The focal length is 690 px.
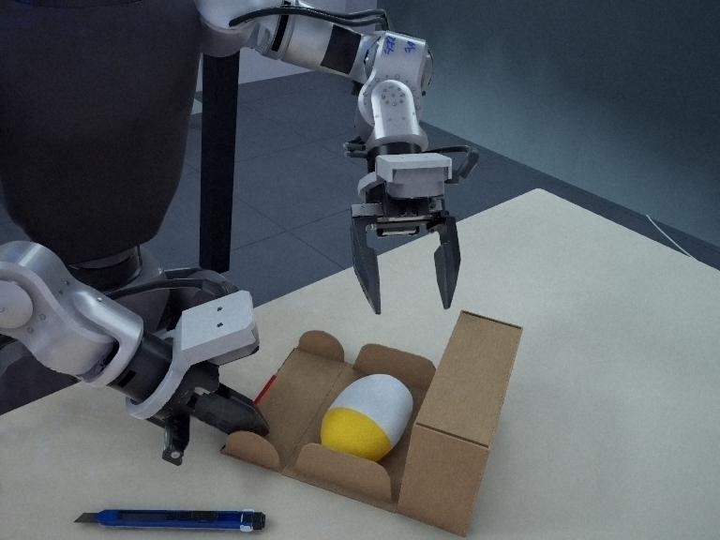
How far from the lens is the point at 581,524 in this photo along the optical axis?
0.535 m

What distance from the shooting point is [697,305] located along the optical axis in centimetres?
80.9

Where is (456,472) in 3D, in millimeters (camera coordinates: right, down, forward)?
(67, 142, 487)

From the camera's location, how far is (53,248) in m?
0.717

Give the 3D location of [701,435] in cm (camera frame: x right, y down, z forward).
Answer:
(30.9, 14.9, 62.7)

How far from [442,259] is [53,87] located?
35.9cm

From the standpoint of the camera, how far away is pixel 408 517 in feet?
1.730

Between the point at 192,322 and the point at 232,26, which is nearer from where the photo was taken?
the point at 192,322

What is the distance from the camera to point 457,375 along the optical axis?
1.729ft

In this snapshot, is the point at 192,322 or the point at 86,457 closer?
the point at 192,322

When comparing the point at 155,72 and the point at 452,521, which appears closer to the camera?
the point at 452,521

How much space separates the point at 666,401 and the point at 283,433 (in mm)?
365

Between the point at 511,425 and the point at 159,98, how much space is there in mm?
445

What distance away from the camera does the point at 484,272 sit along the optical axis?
838 mm

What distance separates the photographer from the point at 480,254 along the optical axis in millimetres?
874

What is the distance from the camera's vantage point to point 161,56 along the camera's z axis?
0.640 m

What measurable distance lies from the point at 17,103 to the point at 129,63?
0.101 m
